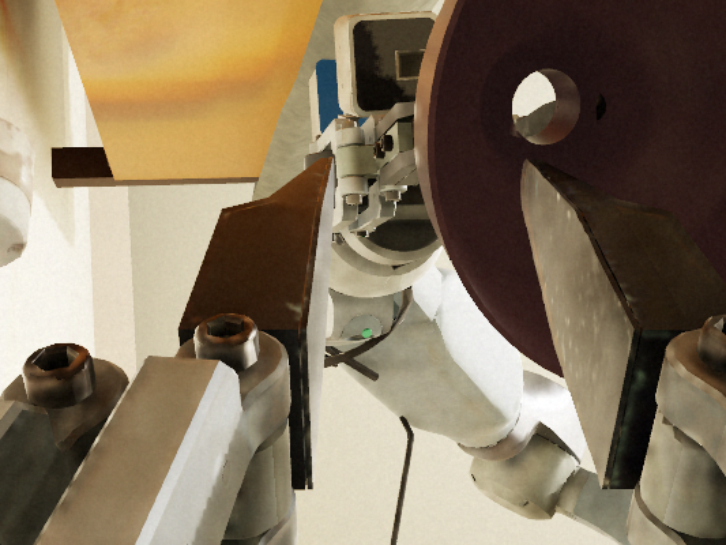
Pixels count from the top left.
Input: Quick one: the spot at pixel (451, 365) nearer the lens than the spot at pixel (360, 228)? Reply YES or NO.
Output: NO
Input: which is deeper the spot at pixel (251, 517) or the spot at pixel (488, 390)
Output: The spot at pixel (488, 390) is further away.
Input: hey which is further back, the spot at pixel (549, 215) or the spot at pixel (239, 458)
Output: The spot at pixel (549, 215).
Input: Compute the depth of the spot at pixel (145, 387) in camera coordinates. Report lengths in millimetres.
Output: I'd estimate 55mm.
